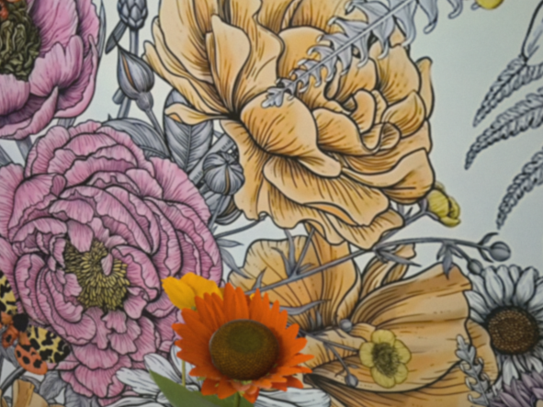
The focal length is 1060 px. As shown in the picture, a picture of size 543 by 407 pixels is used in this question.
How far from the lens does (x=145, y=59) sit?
3.918ft

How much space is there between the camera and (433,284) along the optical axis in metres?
1.108

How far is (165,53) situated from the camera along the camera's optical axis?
1181mm

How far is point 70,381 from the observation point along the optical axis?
1362mm

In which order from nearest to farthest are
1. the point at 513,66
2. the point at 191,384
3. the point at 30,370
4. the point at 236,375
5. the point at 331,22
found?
1. the point at 236,375
2. the point at 513,66
3. the point at 331,22
4. the point at 191,384
5. the point at 30,370

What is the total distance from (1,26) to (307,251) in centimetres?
46.0

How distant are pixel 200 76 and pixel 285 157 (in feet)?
0.428

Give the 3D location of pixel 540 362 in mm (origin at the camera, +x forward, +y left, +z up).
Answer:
(1079, -271, -160)

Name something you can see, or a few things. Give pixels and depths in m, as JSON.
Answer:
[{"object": "orange sunflower", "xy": [239, 333], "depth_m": 0.729}]

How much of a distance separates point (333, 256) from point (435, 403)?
19.0cm

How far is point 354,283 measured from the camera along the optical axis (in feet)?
3.767

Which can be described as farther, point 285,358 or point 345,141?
point 345,141

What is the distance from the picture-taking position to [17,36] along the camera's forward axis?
126.1 cm

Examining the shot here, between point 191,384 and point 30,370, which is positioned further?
point 30,370

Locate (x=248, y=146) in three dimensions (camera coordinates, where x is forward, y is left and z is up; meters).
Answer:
(1.165, 0.025, 0.062)

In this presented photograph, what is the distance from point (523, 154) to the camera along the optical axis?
3.396 feet

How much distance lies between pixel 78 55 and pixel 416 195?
42.9 centimetres

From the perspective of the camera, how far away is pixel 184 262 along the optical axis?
4.066 feet
